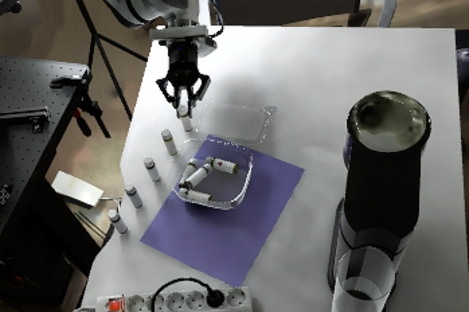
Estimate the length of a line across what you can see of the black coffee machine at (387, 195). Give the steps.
True size ≈ 11.5 cm
Edges: (345, 190), (418, 200)
Size in the image = sqrt((418 - 345)^2 + (200 - 190)^2) = 74 px
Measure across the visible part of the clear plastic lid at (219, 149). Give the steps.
True size ≈ 16.6 cm
Edges: (191, 139), (256, 163)
Size in the image = sqrt((256 - 191)^2 + (163 - 139)^2) = 69 px
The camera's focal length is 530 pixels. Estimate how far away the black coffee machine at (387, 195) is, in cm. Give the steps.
Depth = focal length * true size / size in the image = 530 * 11.5 / 74 = 82.4 cm
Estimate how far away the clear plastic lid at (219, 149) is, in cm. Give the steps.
Depth = focal length * true size / size in the image = 530 * 16.6 / 69 = 127.5 cm
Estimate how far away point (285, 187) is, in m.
1.21
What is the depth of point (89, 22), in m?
1.81
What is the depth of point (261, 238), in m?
1.16
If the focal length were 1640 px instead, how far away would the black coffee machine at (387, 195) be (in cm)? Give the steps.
Depth = focal length * true size / size in the image = 1640 * 11.5 / 74 = 254.9 cm
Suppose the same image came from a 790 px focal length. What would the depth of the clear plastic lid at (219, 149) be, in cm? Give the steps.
Depth = focal length * true size / size in the image = 790 * 16.6 / 69 = 190.1 cm
